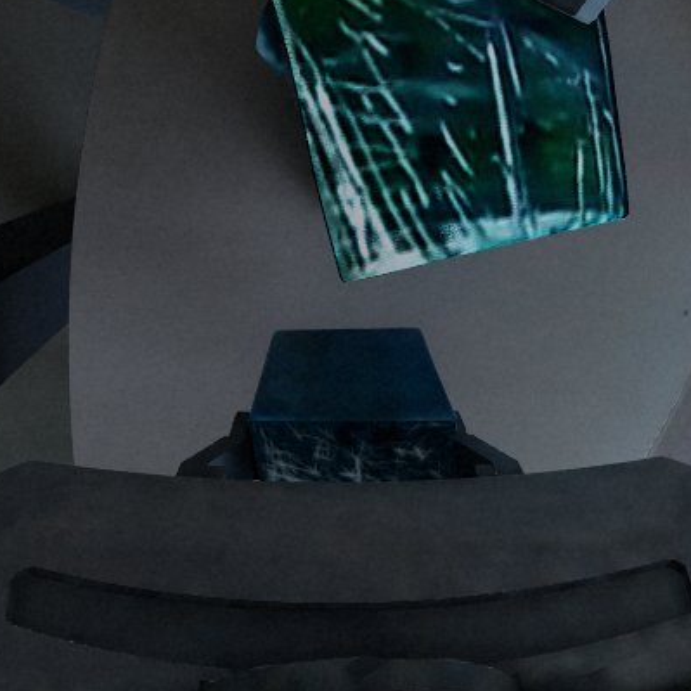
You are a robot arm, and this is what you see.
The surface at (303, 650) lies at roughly 7.6 cm from the camera.
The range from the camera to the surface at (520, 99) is 10.8 cm.
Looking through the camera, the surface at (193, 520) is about 10.1 cm away.
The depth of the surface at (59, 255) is 60.9 cm.
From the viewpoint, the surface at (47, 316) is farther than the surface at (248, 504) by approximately 51.0 cm.
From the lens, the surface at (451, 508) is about 10.6 cm away.
